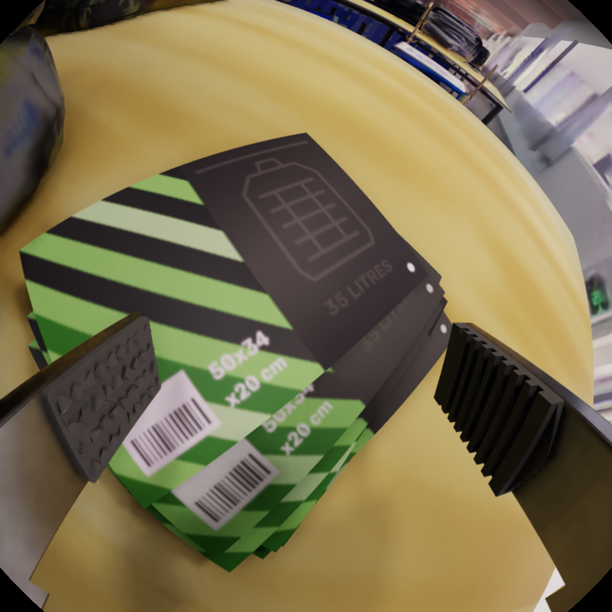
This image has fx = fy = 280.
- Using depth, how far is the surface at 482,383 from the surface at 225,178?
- Approx. 15 centimeters
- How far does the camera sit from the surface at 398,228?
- Approx. 21 centimeters
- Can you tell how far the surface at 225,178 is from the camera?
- Approx. 14 centimeters
